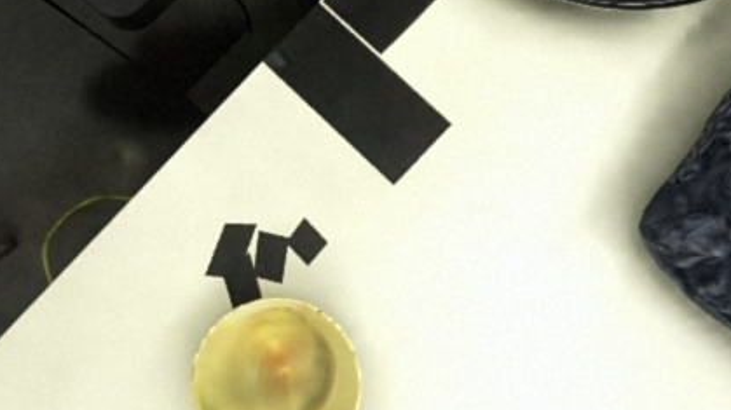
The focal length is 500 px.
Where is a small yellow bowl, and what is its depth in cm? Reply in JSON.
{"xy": [260, 407], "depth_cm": 26.9}
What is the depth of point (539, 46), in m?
0.300
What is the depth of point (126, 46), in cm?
109.3
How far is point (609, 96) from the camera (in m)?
0.298
